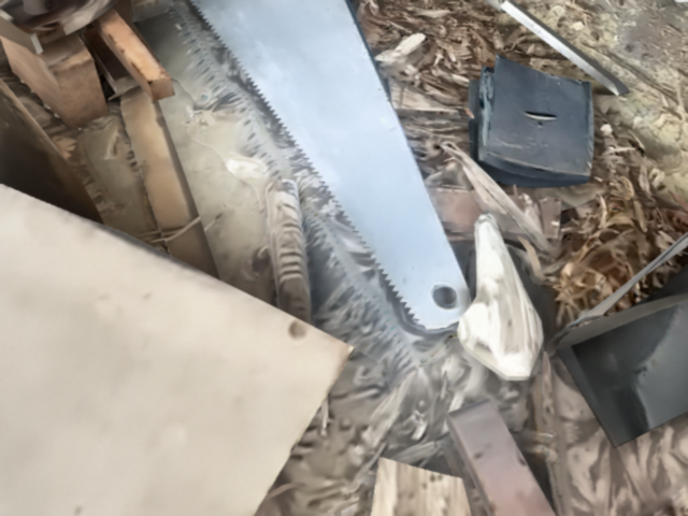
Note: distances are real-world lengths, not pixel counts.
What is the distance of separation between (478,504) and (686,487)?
0.277 feet

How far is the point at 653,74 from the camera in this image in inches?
24.49

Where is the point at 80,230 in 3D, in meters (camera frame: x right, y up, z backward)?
(-0.112, 0.012, -0.463)

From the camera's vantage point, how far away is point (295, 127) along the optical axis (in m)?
0.58

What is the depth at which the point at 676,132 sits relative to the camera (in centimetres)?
59.2

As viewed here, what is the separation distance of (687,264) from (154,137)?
28.4cm

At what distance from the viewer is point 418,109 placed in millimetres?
591

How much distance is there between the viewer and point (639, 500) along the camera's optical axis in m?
0.44

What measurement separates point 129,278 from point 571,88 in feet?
0.89

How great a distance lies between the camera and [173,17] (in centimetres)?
65.0

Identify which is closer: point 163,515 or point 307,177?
point 163,515

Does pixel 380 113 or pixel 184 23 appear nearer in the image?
pixel 380 113

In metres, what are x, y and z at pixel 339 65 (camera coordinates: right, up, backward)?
(-0.003, 0.107, -0.605)

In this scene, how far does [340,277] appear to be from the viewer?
1.747 feet

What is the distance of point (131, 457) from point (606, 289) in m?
0.23

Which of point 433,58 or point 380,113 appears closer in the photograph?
point 380,113

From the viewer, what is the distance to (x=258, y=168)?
58.0 centimetres

